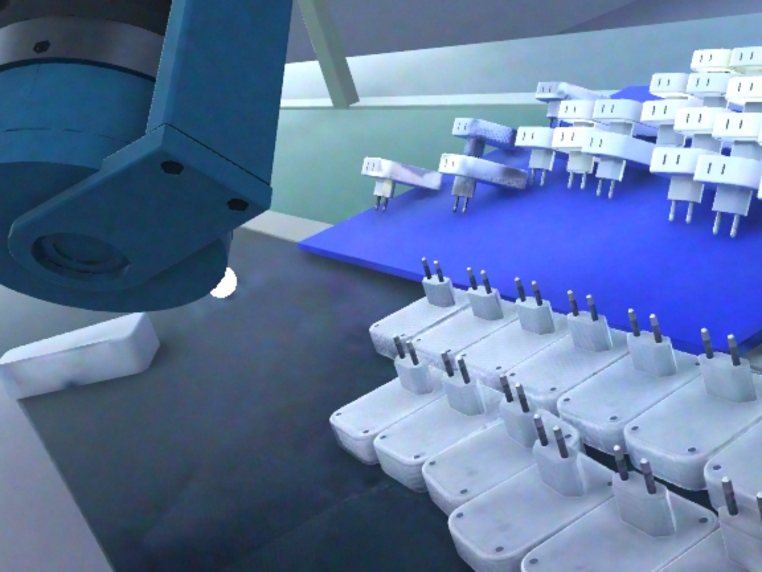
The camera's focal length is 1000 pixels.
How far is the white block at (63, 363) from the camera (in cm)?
95.1
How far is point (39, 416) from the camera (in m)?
0.917
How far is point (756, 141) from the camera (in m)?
0.859
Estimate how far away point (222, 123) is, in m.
0.231
